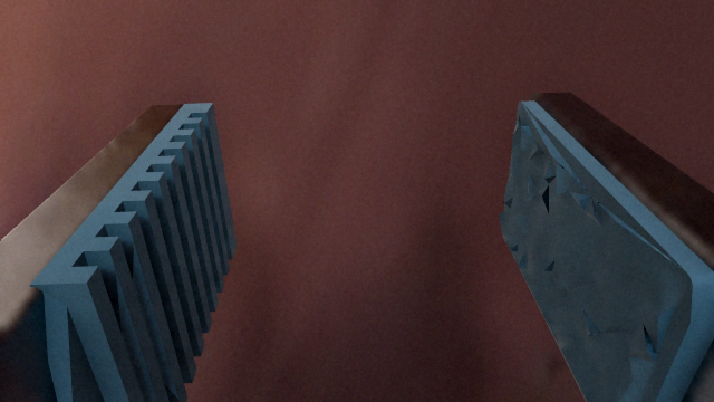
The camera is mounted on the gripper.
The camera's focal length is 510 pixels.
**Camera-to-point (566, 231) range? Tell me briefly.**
Depth: 5.6 centimeters.

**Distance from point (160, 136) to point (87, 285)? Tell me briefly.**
Just about 2.8 centimeters.

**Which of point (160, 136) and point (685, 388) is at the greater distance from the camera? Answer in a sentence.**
Point (160, 136) lies farther out.

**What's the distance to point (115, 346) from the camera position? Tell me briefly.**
4.0 centimeters.

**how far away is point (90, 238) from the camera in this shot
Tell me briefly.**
4.1 centimeters or so.

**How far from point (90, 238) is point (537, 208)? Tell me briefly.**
approx 5.1 centimeters

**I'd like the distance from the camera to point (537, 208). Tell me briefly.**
6.5 centimeters or so.

